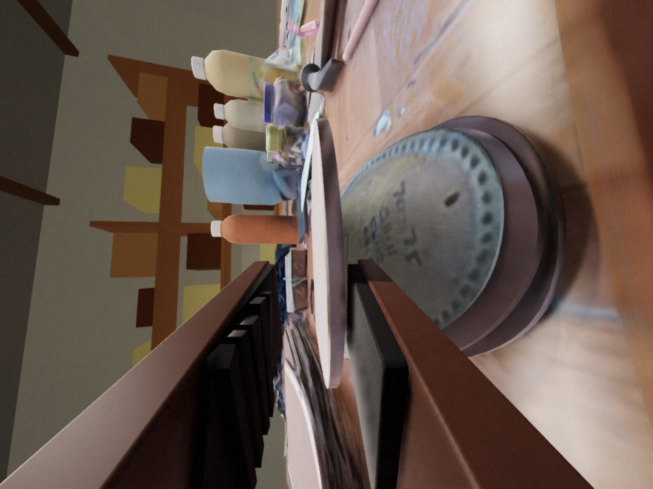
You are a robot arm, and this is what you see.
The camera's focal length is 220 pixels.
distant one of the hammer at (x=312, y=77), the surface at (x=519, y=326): hammer at (x=312, y=77)
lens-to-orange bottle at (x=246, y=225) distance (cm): 51.8
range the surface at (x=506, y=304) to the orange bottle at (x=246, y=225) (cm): 51.5
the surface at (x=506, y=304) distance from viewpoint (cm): 7.6
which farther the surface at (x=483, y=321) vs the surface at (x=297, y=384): surface at (x=297, y=384)
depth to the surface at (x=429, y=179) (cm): 10.8
